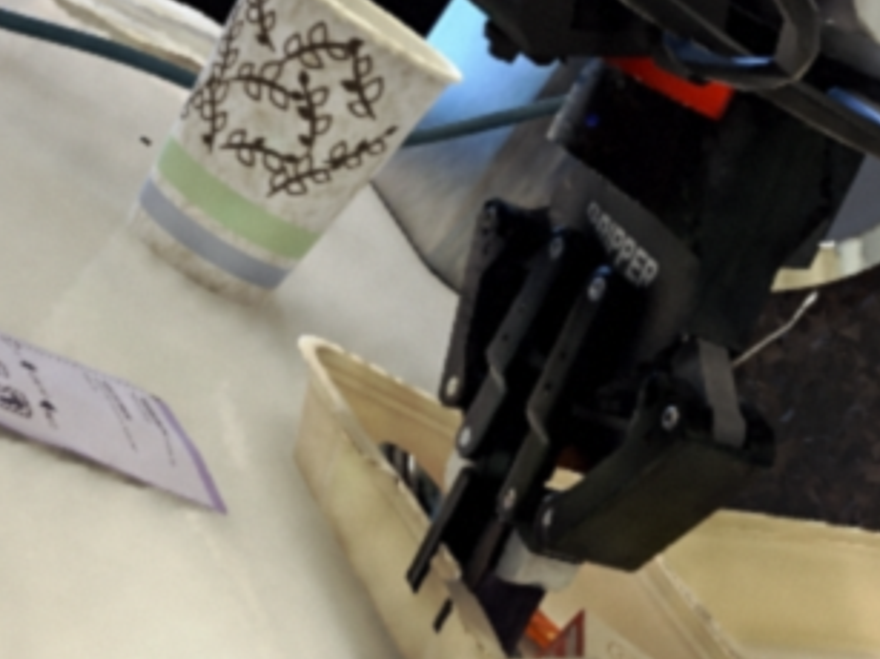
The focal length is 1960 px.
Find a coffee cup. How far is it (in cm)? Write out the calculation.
Position in the image: (233, 222)
Endpoints: (195, 84), (357, 192)
Span in the image = √((357 − 195)² + (192 − 84)²) = 195 px
Real span ≈ 7.0 cm
Depth = focal length × real span / span in the image = 1960 × 7.0 / 195 = 70.4 cm
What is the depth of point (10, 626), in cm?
40.1
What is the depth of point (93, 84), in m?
0.893
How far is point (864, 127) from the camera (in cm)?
38.1
